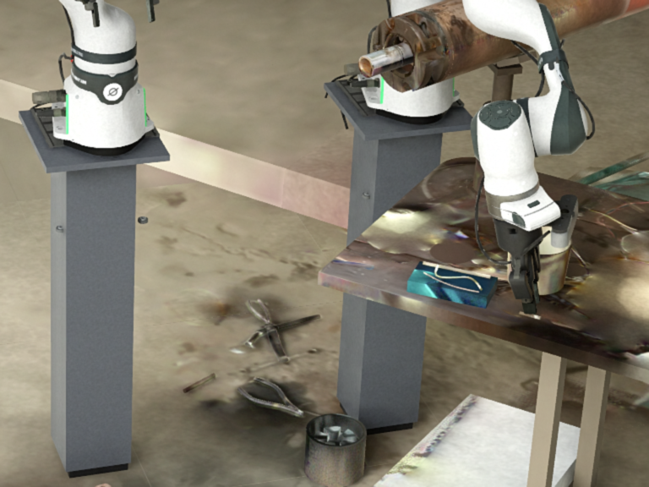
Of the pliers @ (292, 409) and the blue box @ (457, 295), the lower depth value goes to the blue box.
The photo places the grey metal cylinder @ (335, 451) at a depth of 4.48 m.
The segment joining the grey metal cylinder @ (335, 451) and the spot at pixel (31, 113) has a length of 0.89 m.
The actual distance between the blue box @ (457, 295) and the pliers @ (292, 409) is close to 1.05 m.
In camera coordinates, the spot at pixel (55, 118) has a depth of 4.19 m.
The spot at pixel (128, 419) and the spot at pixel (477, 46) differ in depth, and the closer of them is the spot at pixel (477, 46).
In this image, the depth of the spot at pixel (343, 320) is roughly 4.68 m.
